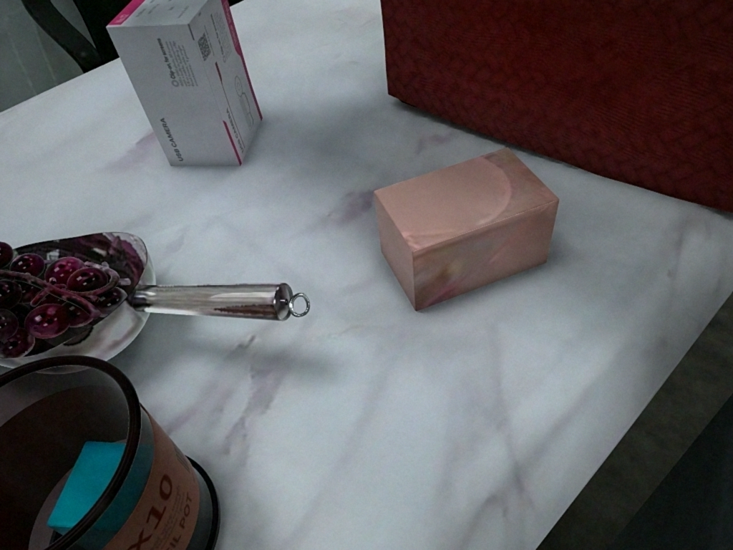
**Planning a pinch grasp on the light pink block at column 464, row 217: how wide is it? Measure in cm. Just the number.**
8.2

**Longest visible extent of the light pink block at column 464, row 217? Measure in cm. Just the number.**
11.5

